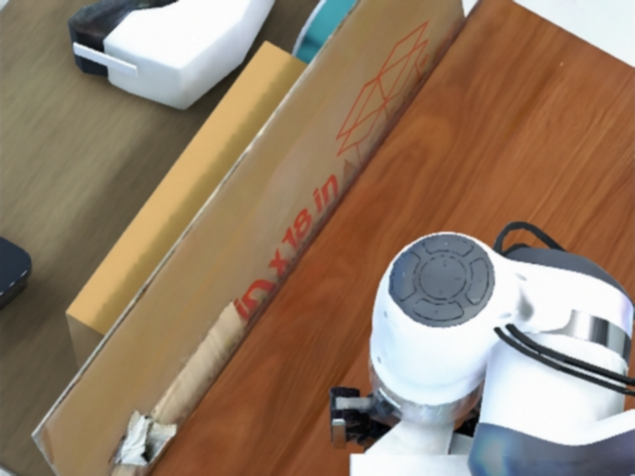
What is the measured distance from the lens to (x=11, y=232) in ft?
7.173

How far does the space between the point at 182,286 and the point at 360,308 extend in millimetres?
188

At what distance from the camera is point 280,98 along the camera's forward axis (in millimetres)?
2005

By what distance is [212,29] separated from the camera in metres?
2.171

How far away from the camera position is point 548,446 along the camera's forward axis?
1495 mm

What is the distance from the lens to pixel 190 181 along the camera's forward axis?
197.1 cm

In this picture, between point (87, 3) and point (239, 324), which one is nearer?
point (239, 324)

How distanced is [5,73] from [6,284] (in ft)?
0.819

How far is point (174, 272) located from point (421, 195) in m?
0.286

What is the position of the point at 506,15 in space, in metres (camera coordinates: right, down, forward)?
(0.176, -0.208, 2.130)

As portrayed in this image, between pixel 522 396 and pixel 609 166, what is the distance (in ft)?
1.927

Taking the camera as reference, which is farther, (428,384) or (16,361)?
(16,361)

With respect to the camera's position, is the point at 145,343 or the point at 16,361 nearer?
the point at 145,343

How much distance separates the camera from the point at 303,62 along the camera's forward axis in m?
2.019

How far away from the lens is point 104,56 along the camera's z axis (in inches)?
85.68

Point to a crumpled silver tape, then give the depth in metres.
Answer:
(133, 446), 1.924 metres

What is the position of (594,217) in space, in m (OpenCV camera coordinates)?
(0.248, -0.018, 2.047)

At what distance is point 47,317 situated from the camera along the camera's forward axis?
2.151 meters
